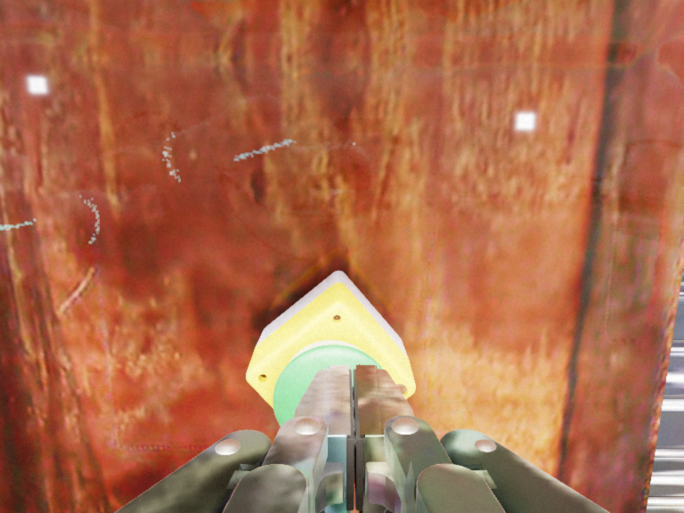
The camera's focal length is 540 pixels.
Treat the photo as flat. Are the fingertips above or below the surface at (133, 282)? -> The fingertips appear below the surface at (133, 282) in the photo.
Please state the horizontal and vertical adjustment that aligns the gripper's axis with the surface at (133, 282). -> The in-plane displacement from the gripper axis to the surface at (133, 282) amounts to 13.8cm to the left and 2.5cm down.
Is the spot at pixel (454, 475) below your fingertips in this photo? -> Yes.
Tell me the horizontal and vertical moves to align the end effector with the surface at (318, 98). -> 1.7cm to the left and 8.9cm up should do it.
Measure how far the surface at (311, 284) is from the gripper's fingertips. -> About 19.8cm straight-line.
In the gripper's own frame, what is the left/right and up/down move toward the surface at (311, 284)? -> To line the gripper up with the surface at (311, 284) in its own frame, it should move 2.3cm to the left and 2.7cm down.
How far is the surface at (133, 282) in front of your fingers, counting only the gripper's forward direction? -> 19.5cm.
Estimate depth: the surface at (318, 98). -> 32.1cm from the camera.
